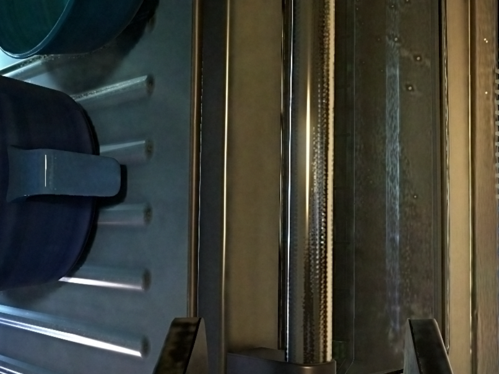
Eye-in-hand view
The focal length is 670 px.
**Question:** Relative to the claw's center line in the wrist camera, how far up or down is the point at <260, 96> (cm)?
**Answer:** A correction of 2.8 centimetres up.

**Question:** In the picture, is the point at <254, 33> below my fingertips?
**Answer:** Nope.

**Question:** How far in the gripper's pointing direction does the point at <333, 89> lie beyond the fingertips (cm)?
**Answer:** 11.1 centimetres in the pointing direction.

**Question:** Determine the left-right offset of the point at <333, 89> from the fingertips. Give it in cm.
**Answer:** Looks like 0.9 centimetres right.

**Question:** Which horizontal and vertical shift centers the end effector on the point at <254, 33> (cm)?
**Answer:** Adjust 2.2 centimetres left and 5.2 centimetres up.

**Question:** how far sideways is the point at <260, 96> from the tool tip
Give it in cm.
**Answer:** Roughly 2.0 centimetres left.

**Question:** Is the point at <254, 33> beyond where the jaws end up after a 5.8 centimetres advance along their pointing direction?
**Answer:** yep

